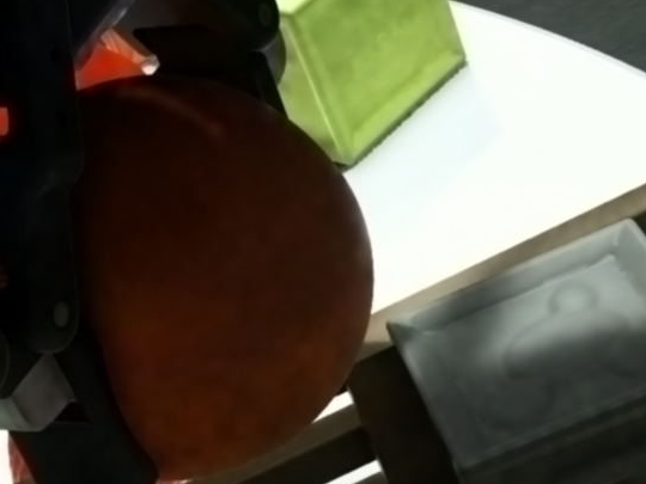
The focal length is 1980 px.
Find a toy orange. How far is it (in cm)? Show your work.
Position in the image: (199, 208)
Edge pixels: (204, 78), (244, 465)
Size in pixels = √((244 - 204)² + (465 - 78)²) = 389 px
Actual size ≈ 6.5 cm
Distance = focal length · actual size / size in pixels = 1980 · 6.5 / 389 = 33.1 cm
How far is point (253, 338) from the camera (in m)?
0.314
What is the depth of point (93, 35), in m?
0.310
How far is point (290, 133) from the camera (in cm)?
32.9
